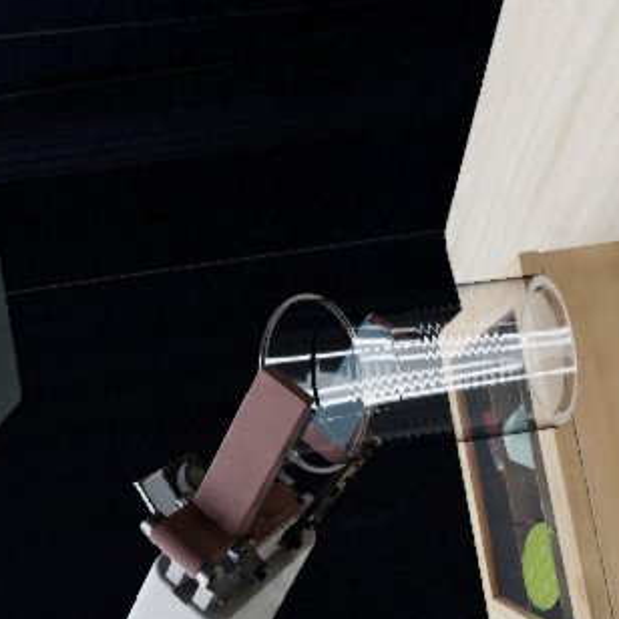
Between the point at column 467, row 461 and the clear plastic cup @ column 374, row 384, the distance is 0.36 metres.
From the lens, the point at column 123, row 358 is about 1.95 metres away.
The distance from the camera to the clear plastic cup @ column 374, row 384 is 0.25 metres.
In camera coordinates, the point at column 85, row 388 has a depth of 1.96 metres.
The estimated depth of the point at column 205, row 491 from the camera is 0.28 metres.
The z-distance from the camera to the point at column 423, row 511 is 1.87 metres.
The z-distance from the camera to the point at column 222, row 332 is 1.97 metres.
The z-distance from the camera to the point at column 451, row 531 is 1.86 metres.
